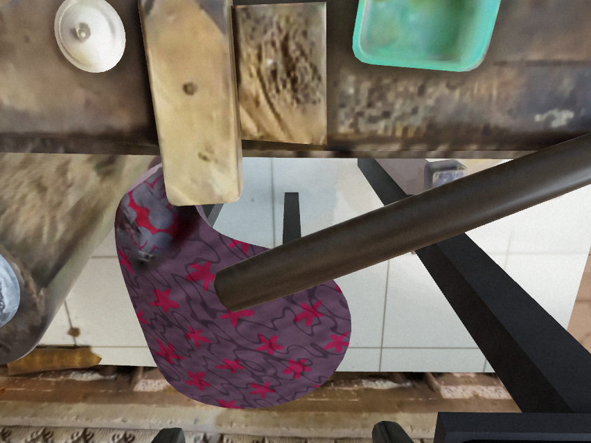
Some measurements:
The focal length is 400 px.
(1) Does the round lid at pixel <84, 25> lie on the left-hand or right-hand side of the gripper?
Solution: left
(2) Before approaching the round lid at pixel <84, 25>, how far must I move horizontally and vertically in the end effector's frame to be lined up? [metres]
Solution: left 0.070 metres, up 0.090 metres
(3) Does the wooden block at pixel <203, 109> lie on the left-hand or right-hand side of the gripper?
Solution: left
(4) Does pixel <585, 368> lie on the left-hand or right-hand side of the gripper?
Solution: right
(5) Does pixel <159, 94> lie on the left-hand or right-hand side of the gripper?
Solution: left
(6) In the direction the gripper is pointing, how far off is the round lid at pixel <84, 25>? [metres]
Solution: 0.101 metres
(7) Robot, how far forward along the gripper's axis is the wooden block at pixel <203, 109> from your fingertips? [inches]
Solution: 3.4 inches
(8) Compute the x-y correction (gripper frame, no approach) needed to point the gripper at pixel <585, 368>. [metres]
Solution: right 0.201 metres, down 0.107 metres
